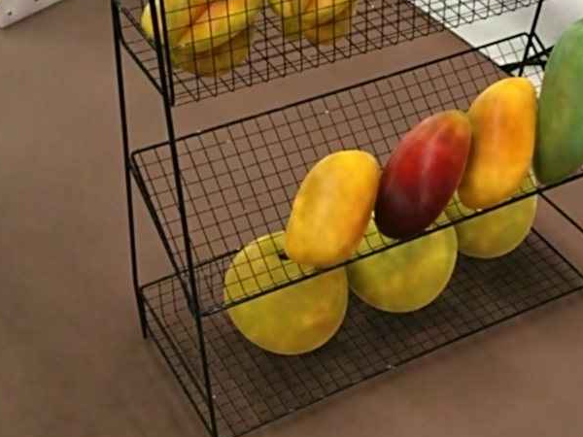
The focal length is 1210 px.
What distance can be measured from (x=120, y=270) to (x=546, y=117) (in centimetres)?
46.8

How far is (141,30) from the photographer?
2.628 ft

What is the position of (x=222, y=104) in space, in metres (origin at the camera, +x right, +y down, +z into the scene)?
(-0.083, -0.138, 1.467)

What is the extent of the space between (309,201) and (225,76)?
0.593 m

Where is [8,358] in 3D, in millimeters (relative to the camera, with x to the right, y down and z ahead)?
(-259, 129, 1148)

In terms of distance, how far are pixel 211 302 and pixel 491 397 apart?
0.293m

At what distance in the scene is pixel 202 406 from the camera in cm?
108.4

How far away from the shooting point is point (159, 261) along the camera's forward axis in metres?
1.243

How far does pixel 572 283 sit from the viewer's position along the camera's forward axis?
3.862 ft

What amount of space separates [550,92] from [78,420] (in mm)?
499

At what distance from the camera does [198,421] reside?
107.0 cm

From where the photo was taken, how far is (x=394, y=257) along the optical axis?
1.069 meters

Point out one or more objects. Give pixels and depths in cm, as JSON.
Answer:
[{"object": "yellow mango", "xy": [331, 221], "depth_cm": 95.2}, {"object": "green mango", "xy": [582, 121], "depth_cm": 99.7}, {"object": "red mango", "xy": [427, 175], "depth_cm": 97.7}]

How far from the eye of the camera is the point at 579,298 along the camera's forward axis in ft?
3.802

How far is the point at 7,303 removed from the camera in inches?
47.57
